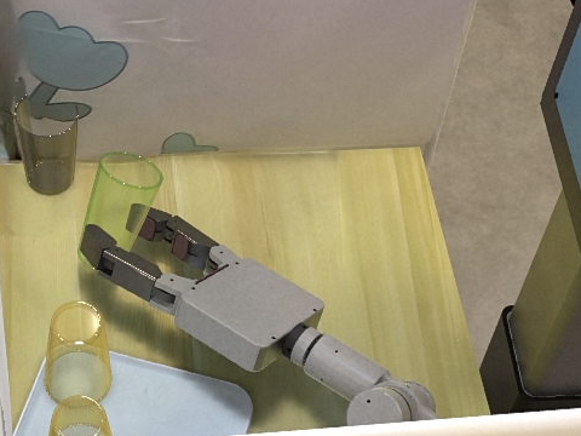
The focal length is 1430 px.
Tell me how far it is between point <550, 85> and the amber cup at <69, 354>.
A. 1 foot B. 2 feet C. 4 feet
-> B.
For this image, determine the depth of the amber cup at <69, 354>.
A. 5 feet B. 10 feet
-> A.
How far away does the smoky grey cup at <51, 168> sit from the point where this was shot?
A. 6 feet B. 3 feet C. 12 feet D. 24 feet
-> A.
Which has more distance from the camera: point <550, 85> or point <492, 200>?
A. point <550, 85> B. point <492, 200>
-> B.
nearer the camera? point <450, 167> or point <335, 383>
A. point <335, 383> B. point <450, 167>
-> A.
